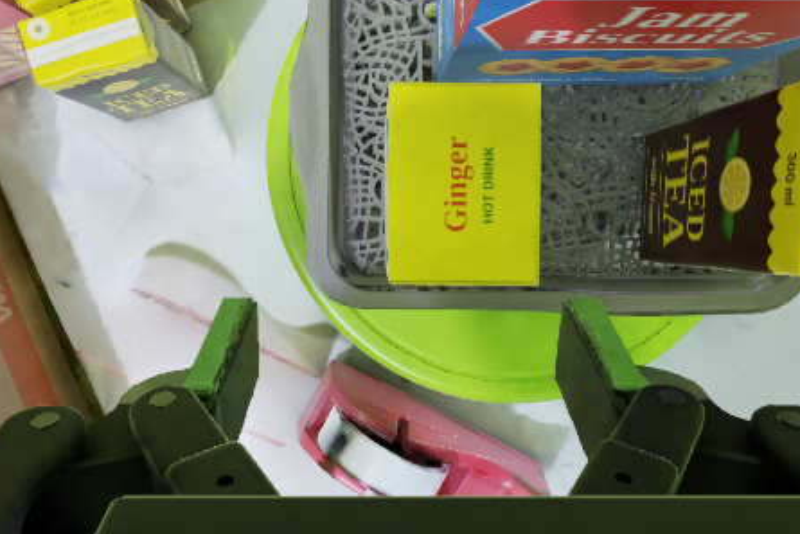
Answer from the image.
Estimate the true distance between the gray container seen at column 324, row 78 and the small yellow box seen at column 459, row 222. -> approximately 13.2 cm
Any idea how wide the small yellow box seen at column 459, row 222 is? -> approximately 5.0 cm
distance from camera to the small yellow box seen at column 459, row 222? -> approximately 21.7 cm
Range to the gray container? -> approximately 31.2 cm
